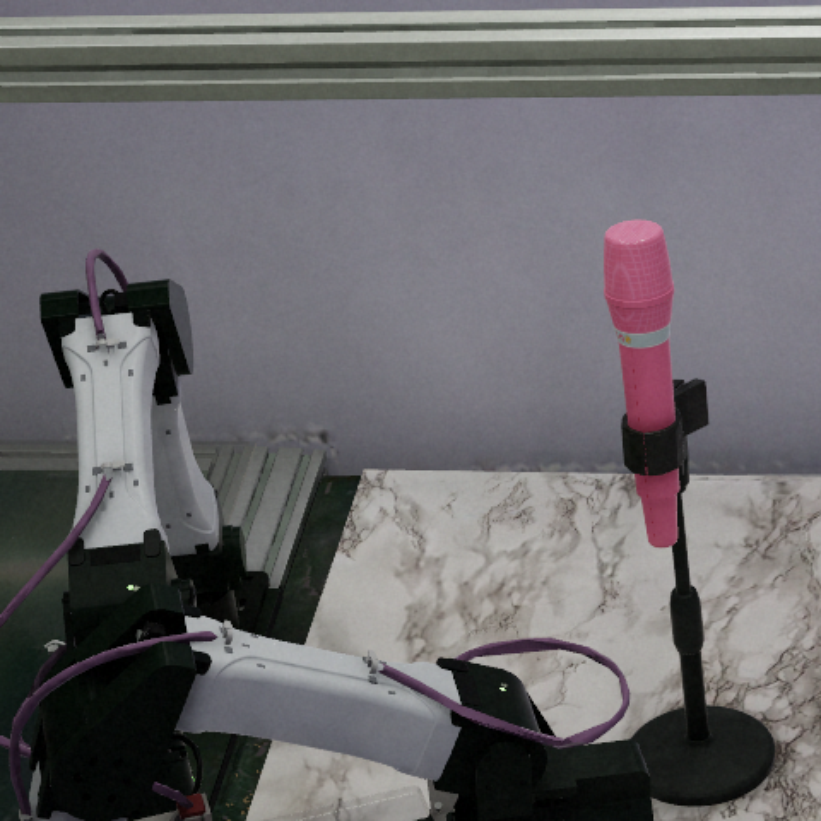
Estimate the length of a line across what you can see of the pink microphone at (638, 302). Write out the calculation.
Real size ≈ 14.9 cm
Edge pixels: (637, 220), (640, 430)
Size in pixels = √((640 - 637)² + (430 - 220)²) = 210 px
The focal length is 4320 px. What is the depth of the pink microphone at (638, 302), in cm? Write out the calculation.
Distance = focal length · real size / size in pixels = 4320 · 14.9 / 210 = 306.5 cm
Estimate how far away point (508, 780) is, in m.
2.703
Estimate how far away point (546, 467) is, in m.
3.547
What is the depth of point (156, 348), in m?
2.997
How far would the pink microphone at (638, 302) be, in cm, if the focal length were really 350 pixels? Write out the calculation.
Distance = focal length · real size / size in pixels = 350 · 14.9 / 210 = 24.8 cm
